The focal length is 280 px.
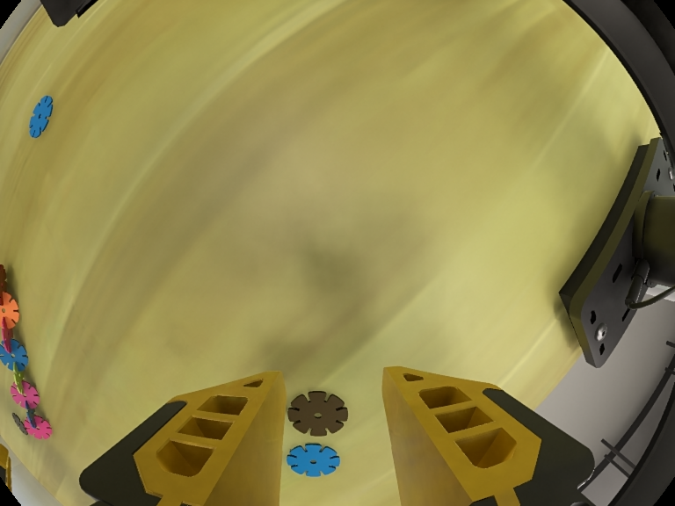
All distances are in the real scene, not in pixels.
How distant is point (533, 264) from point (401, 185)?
0.093 meters

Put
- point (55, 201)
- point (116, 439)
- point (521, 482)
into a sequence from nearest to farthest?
1. point (521, 482)
2. point (55, 201)
3. point (116, 439)

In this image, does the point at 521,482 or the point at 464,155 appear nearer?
the point at 521,482

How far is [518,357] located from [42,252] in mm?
323

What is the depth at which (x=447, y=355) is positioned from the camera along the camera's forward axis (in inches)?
5.36

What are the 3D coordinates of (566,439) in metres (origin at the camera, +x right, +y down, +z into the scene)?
(0.042, 0.035, 0.031)

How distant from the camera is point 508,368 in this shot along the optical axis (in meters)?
0.141

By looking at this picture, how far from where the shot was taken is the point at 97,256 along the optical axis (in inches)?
4.68

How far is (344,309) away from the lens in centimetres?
13.0

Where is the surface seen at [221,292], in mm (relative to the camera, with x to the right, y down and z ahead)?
(-56, 19, 125)

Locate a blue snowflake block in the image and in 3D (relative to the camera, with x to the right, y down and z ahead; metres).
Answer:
(314, 470), at (-0.015, 0.138, 0.139)

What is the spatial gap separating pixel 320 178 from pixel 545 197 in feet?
0.425

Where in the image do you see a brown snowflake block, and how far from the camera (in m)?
(307, 421), 0.134 m

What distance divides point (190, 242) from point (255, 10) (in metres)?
0.133

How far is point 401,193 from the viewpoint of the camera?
125 mm

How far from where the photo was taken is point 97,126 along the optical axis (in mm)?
110

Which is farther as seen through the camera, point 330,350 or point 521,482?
point 330,350

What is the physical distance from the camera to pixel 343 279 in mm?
128

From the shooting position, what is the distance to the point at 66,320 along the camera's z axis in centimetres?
12.1
